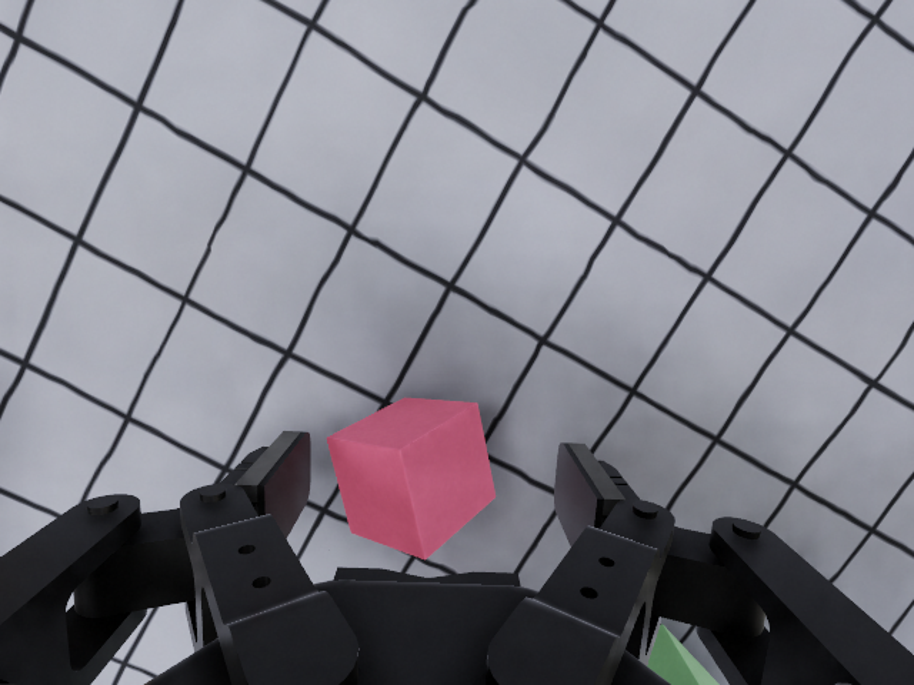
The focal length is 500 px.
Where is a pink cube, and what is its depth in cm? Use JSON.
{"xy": [393, 478], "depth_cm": 13.8}
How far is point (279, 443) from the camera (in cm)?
13.4
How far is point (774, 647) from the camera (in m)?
0.08
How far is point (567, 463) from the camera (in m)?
0.14
